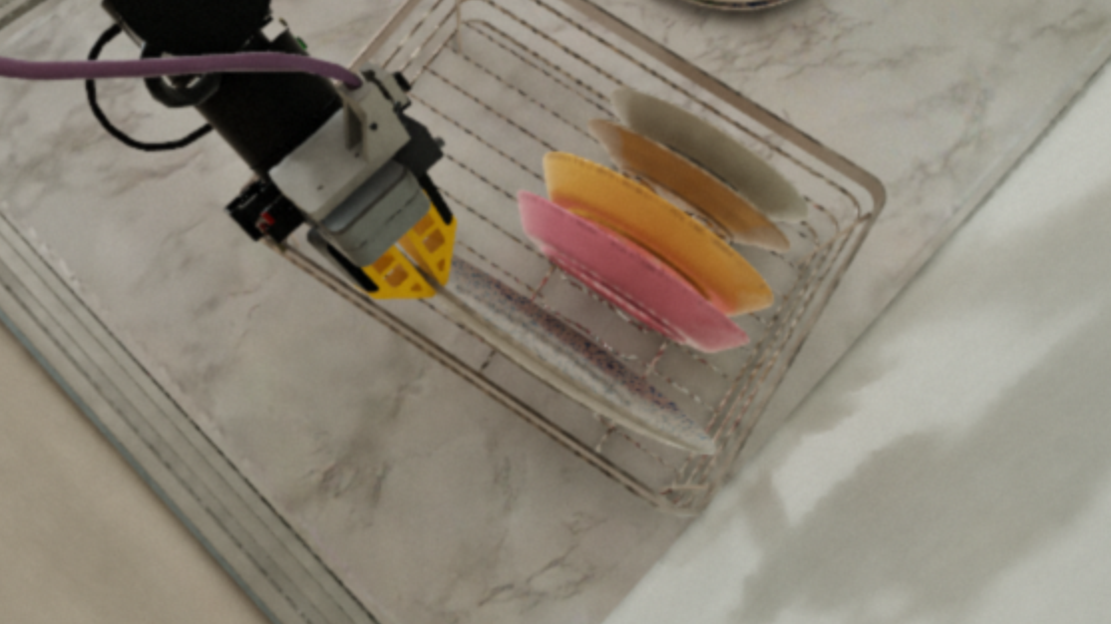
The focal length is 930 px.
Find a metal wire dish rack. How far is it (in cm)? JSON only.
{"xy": [838, 164], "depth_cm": 71.8}
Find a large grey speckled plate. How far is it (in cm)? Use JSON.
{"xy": [633, 399], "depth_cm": 61.1}
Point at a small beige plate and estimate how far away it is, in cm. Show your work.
Pixel: (659, 164)
Edge pixels: (586, 122), (785, 251)
Size in the image = sqrt((785 - 586)^2 + (251 - 122)^2) = 237 px
True size: about 17.7 cm
Distance = focal length * true size / size in the image = 930 * 17.7 / 237 = 69.5 cm
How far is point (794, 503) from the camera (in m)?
0.500
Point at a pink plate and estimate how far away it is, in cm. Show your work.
Pixel: (599, 250)
Edge pixels: (518, 206), (731, 348)
Size in the image = sqrt((731 - 518)^2 + (348 - 206)^2) = 256 px
True size: about 17.6 cm
Distance = focal length * true size / size in the image = 930 * 17.6 / 256 = 63.9 cm
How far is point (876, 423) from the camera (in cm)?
49.2
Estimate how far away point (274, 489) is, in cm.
71.3
